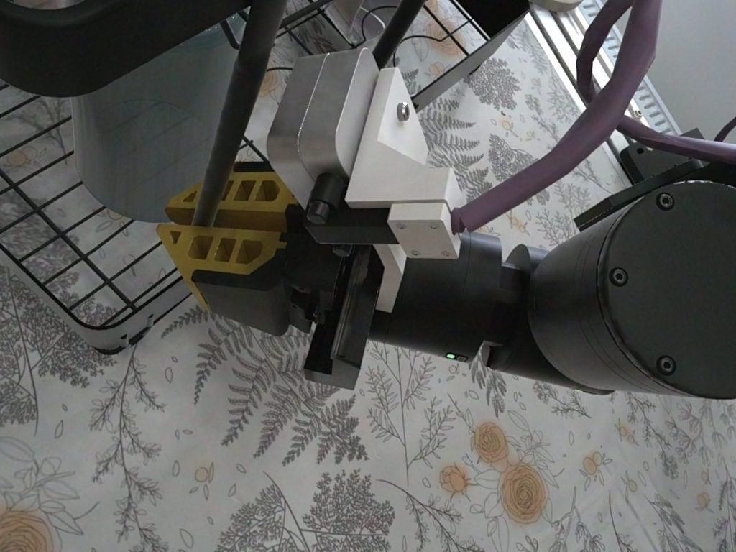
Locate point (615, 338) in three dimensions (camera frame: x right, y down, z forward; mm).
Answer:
(63, 16, 133)

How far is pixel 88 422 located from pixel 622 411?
386 millimetres

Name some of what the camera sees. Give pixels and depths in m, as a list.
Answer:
- black dish rack [86,49]: 0.088 m

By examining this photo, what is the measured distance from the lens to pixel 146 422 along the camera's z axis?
0.960ft

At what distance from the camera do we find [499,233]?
43.4cm

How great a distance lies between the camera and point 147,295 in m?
0.31

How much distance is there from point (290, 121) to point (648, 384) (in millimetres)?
121

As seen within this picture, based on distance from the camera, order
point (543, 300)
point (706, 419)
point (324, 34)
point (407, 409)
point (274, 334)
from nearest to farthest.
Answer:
point (543, 300), point (274, 334), point (407, 409), point (324, 34), point (706, 419)

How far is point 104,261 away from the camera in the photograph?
0.31 m

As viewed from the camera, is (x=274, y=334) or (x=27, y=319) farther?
(x=27, y=319)

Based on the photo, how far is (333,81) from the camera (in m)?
0.15

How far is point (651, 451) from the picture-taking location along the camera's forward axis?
424 millimetres

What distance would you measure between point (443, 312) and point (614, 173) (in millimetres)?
393

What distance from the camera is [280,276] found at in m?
0.20

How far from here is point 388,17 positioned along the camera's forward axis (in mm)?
435

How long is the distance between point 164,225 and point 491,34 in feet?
1.18

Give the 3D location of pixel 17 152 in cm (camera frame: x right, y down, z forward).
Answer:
(-20.7, -7.3, 31.1)

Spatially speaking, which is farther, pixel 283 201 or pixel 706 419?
pixel 706 419
